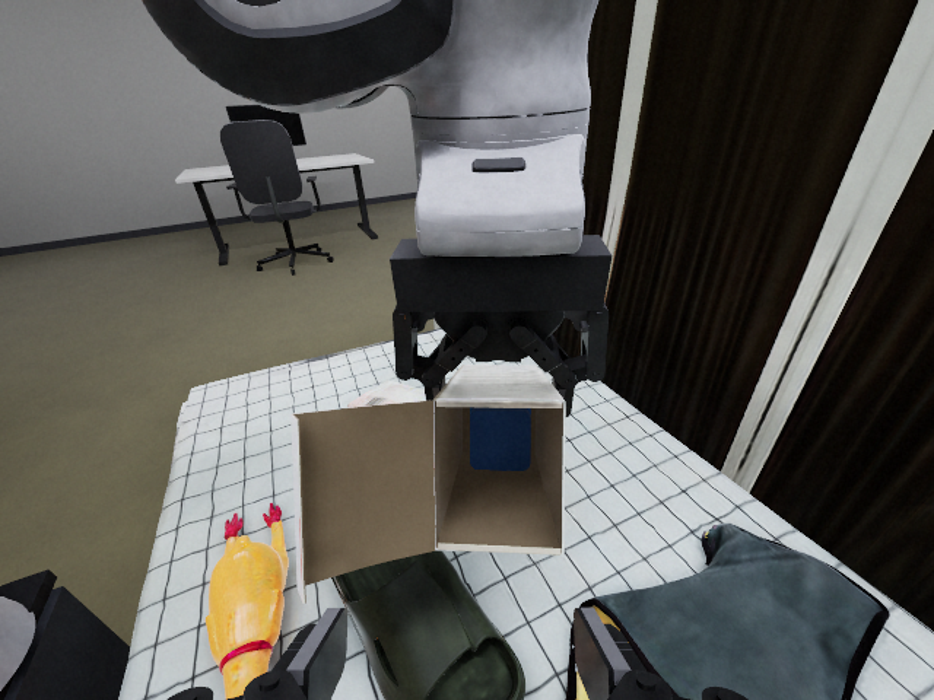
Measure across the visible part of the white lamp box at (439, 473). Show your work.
Actual size: about 17.1 cm
Endpoints: (295, 501), (564, 450)
Size in the image = sqrt((564 - 295)^2 + (501 - 450)^2) = 274 px
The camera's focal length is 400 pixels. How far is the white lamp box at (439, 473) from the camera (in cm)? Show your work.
Depth = focal length * actual size / size in the image = 400 * 17.1 / 274 = 25.0 cm
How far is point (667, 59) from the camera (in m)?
0.75
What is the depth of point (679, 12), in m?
0.70
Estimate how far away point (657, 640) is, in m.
0.36
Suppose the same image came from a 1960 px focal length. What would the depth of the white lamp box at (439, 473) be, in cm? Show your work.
Depth = focal length * actual size / size in the image = 1960 * 17.1 / 274 = 122.3 cm
